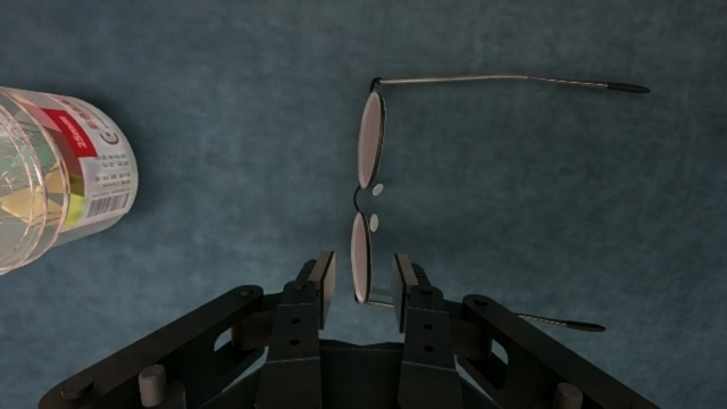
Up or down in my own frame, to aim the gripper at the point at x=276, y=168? Up.
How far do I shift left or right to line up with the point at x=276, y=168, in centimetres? Left 6 centimetres.
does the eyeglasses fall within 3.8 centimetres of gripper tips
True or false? False.
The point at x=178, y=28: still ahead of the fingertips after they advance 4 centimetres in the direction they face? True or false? True.
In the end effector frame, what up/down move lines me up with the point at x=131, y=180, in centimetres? Up 4 centimetres.
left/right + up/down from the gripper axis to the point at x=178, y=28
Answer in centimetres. Left 11 centimetres, up 13 centimetres.
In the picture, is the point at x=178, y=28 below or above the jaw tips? Above.
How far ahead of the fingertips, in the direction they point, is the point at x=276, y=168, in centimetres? 5 centimetres.
